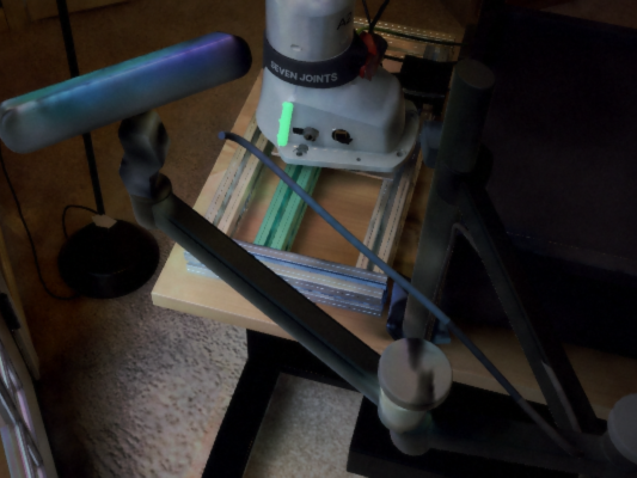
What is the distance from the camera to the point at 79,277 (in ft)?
6.090

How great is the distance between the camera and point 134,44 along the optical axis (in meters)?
2.417

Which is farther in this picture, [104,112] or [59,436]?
[59,436]

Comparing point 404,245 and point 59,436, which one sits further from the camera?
point 59,436

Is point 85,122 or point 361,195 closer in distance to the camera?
point 85,122

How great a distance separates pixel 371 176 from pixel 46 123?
632mm

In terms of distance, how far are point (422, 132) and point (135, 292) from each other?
1.242 meters

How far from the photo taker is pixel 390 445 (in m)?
1.439

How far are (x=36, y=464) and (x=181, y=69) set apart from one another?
40.84 inches

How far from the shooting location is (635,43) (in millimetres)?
1058

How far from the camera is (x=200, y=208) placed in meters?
1.108

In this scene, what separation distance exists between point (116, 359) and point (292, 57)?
984 mm

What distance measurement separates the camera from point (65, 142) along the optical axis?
215.8cm

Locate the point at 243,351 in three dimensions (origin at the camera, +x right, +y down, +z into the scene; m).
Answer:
(-0.163, 0.245, 1.792)

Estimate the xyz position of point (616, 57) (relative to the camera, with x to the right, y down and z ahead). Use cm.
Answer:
(38.1, -23.2, 105.1)

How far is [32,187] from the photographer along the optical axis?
6.754ft

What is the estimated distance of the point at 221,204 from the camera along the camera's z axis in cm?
106.8
